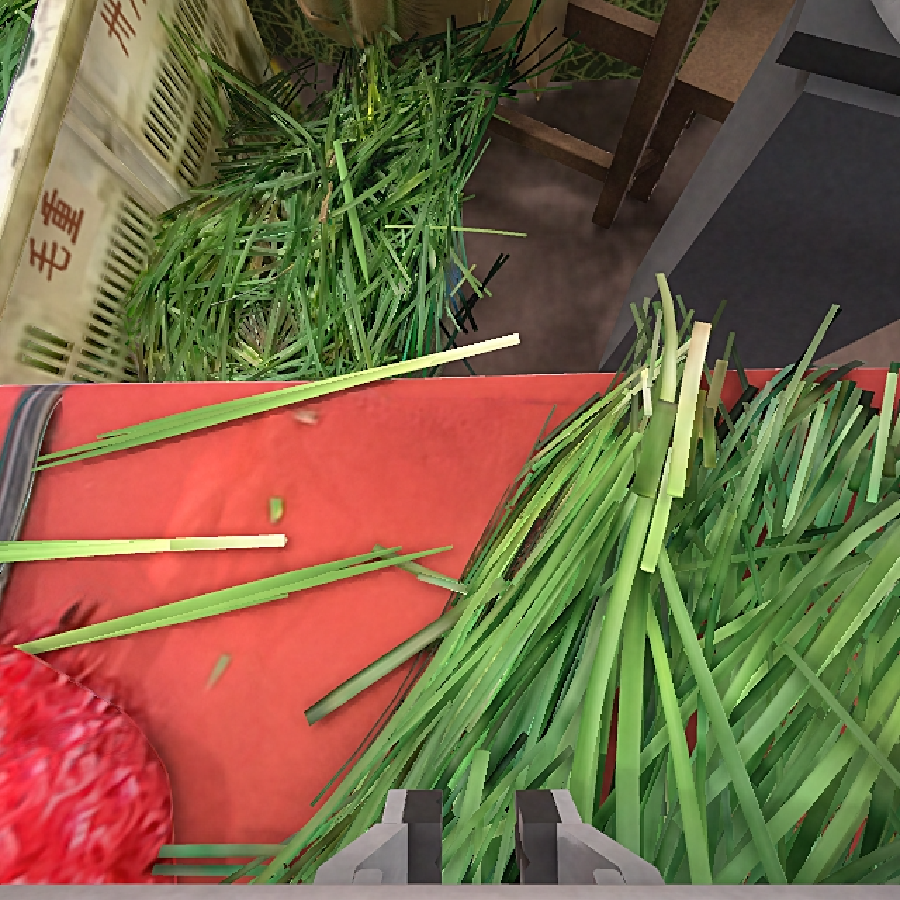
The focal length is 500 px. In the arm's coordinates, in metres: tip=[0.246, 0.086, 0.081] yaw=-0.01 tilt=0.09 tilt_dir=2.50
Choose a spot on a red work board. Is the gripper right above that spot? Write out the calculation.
Red work board: pixel (283, 457)
Going straight down, the gripper lands at: (480, 710)
Gap right in the image: about -0.102 m
Gap up in the image: about 0.114 m
Image right, in the arm's axes = (cos(yaw), sin(yaw)) = (cos(-0.01), sin(-0.01)) = (1.000, -0.010)
Image up, in the arm's axes = (-sin(yaw), cos(yaw)) = (0.010, 1.000)
Move = gap right * image right + gap up * image up = -0.102 * (1.000, -0.010) + 0.114 * (0.010, 1.000) = (-0.101, 0.115) m
New position = tip + move = (0.246, 0.086) + (-0.101, 0.115) = (0.145, 0.201) m
Distance to move = sqrt((-0.101)^2 + 0.115^2) = 0.153 m
Lined up (within 0.02 m)? 0.153 >= 0.02, so no
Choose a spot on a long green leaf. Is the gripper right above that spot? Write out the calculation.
Long green leaf: pixel (252, 402)
Going straight down, the gripper lands at: (480, 710)
Gap right in the image: about -0.119 m
Gap up in the image: about 0.143 m
Image right, in the arm's axes = (cos(yaw), sin(yaw)) = (cos(-0.01), sin(-0.01)) = (1.000, -0.010)
Image up, in the arm's axes = (-sin(yaw), cos(yaw)) = (0.010, 1.000)
Move = gap right * image right + gap up * image up = -0.119 * (1.000, -0.010) + 0.143 * (0.010, 1.000) = (-0.118, 0.144) m
New position = tip + move = (0.246, 0.086) + (-0.118, 0.144) = (0.128, 0.230) m
Distance to move = sqrt((-0.118)^2 + 0.144^2) = 0.186 m
Lined up (within 0.02 m)? 0.186 >= 0.02, so no
